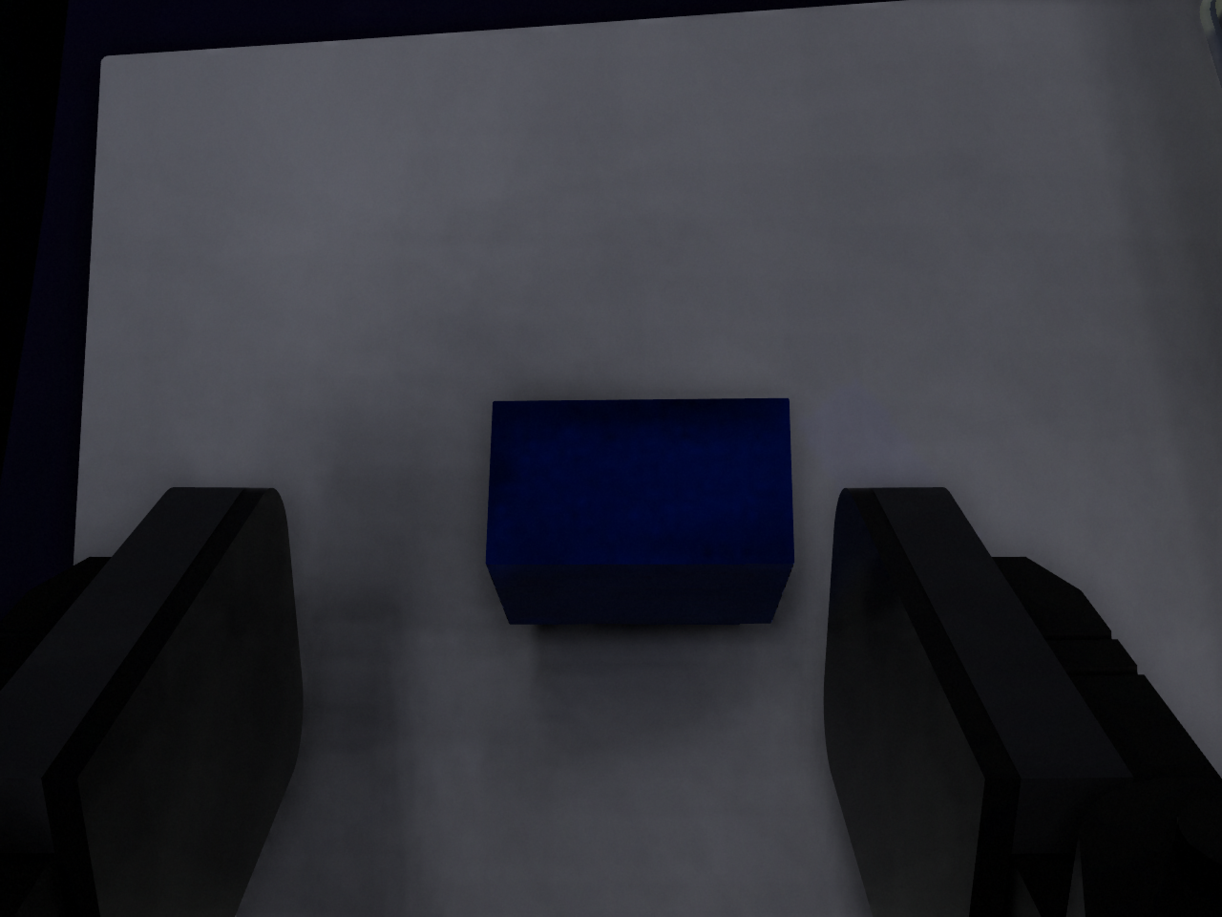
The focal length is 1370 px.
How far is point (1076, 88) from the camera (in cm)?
13.5
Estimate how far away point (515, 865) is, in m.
0.110
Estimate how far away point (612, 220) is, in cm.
13.0
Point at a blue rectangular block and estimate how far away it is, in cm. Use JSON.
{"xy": [705, 473], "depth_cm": 9.4}
